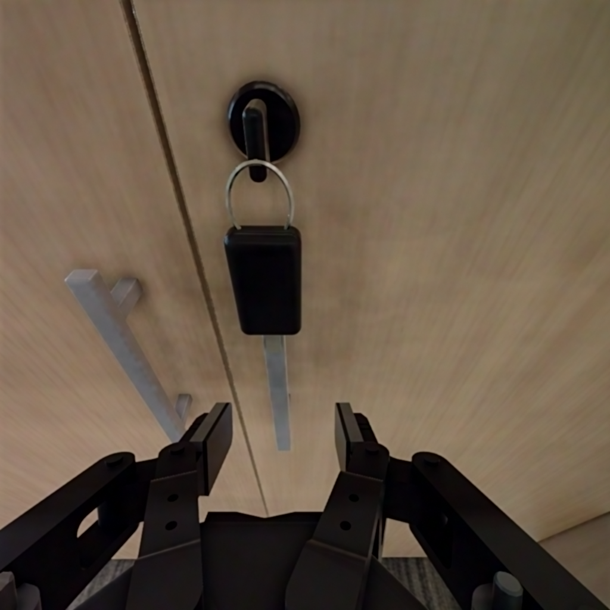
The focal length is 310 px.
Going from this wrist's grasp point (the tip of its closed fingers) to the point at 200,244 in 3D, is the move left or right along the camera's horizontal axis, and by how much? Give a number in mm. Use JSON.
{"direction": "left", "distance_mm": 33}

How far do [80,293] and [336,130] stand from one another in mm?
105

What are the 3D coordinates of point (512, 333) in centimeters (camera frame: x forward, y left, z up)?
(16.5, -11.2, -1.6)

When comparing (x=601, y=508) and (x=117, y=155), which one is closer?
(x=117, y=155)

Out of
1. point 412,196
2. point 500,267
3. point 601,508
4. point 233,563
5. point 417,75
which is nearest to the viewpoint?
point 233,563

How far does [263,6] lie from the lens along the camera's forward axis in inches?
3.12

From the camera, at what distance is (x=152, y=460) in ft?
0.357

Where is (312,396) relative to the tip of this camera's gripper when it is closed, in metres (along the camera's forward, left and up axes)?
(0.058, -0.016, -0.004)

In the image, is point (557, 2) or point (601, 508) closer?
point (557, 2)

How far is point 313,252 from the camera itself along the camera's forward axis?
0.130 meters

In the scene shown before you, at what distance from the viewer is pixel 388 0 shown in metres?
0.079

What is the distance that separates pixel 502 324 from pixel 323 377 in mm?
103

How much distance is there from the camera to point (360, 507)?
0.245ft

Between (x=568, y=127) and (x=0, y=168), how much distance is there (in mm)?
190

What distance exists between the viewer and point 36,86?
0.090 meters

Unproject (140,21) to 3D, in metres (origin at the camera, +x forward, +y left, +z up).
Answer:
(0.081, 0.043, 0.075)

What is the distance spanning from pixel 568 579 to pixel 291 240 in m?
0.098

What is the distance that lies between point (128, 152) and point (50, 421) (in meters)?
0.226

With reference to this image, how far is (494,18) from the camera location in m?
0.081

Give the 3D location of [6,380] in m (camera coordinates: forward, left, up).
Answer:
(0.192, 0.187, -0.047)

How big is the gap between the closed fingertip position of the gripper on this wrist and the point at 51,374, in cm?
15.0

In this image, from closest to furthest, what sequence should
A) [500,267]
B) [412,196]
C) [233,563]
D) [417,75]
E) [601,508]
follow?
[233,563], [417,75], [412,196], [500,267], [601,508]

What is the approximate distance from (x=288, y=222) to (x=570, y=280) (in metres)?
0.137

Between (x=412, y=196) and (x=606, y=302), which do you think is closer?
(x=412, y=196)

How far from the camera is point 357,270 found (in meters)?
0.136

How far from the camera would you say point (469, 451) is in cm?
26.8

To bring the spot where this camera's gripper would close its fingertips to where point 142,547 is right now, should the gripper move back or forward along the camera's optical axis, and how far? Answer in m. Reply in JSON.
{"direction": "back", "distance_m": 0.084}
